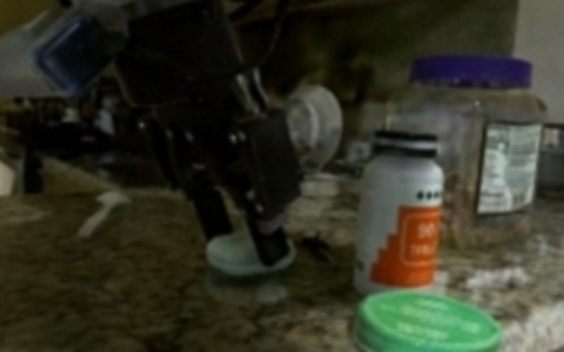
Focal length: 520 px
[INFO] estimated 3D distance, the spot at pixel (374,225) to the white pill bottle at pixel (396,254): 22 mm
[INFO] camera range to the white pill bottle at pixel (396,254): 312 mm
[INFO] the spot at pixel (362,129) distance to camera: 1454 mm
[INFO] estimated depth of the spot at pixel (127,231): 454 mm
[INFO] distance from camera to the spot at pixel (477,195): 447 mm
[INFO] sensor-to-spot at pixel (39,201) distance: 555 mm
[INFO] the spot at pixel (515,73) depth estimate: 454 mm
